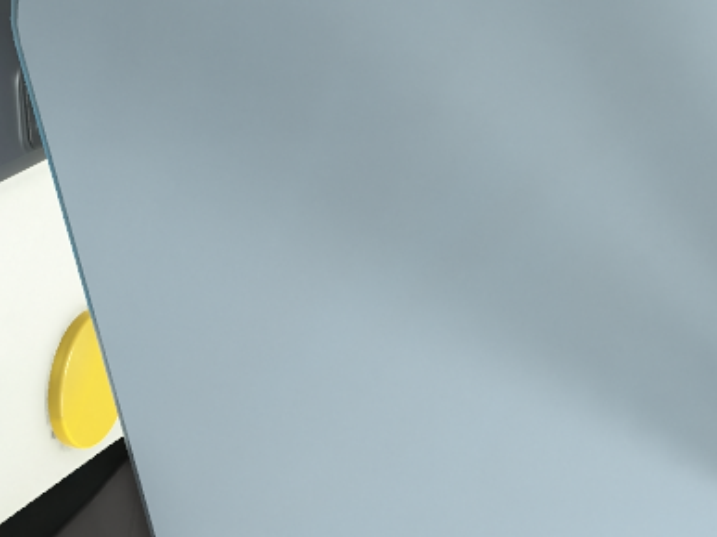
Question: What's the distance from my viewpoint to the spot at pixel <504, 317>?
Answer: ~98 millimetres

Question: checking depth order, the spot at pixel <638, 508> or the spot at pixel <512, 95> nearer the camera?
Answer: The spot at pixel <512, 95>

Question: Depth to the spot at pixel <699, 354>, please.
Answer: ~99 millimetres

Question: Range to the spot at pixel <138, 232>?
Answer: ~96 millimetres

